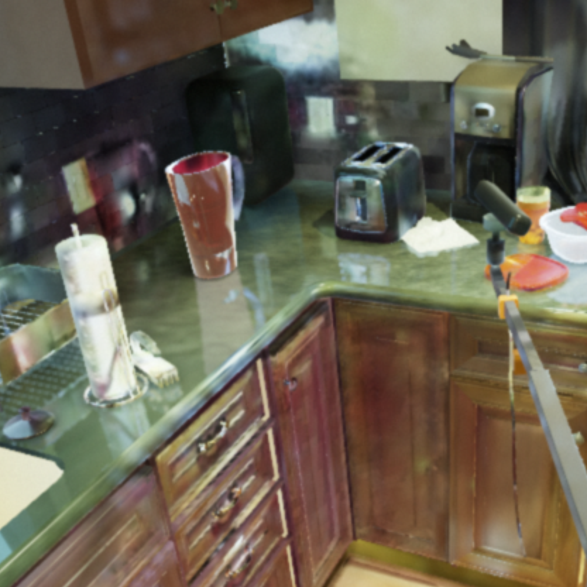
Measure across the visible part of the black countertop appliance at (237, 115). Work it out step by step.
Real span ≈ 38.3 cm
Endpoints: (232, 65), (247, 204)
Span in pixels = √((247 - 232)² + (204 - 65)²) = 140 px
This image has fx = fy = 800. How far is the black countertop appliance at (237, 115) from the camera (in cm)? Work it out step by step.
Distance = focal length × real span / span in pixels = 800 × 38.3 / 140 = 218.9 cm
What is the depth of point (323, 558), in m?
2.11
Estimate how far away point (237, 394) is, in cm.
162.3
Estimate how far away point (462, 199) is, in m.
2.07
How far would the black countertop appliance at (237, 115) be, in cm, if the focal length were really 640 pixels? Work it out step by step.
Distance = focal length × real span / span in pixels = 640 × 38.3 / 140 = 175.1 cm
